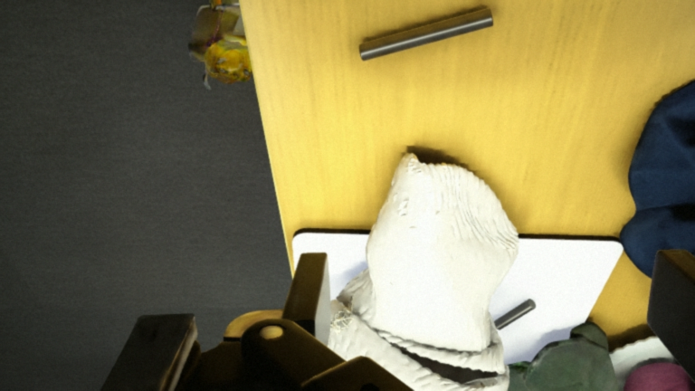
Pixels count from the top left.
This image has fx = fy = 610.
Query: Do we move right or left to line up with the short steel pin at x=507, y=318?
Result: right
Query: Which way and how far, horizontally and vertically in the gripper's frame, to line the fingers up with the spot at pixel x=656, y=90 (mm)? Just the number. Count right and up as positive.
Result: [104, 28]
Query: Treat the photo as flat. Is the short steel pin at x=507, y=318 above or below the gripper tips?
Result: below
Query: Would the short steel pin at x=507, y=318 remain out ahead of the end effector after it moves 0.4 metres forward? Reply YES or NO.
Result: NO
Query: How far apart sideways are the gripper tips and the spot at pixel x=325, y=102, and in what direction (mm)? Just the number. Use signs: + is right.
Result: -54
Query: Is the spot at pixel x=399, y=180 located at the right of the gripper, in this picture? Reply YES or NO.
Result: NO
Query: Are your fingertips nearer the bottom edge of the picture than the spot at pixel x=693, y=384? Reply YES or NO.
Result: NO
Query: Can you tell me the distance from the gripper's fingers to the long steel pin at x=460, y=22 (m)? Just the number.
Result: 0.128
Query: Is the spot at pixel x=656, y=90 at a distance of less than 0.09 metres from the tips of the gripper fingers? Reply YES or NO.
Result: NO
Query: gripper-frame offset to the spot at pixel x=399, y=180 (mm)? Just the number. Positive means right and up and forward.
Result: [-17, -19, 141]
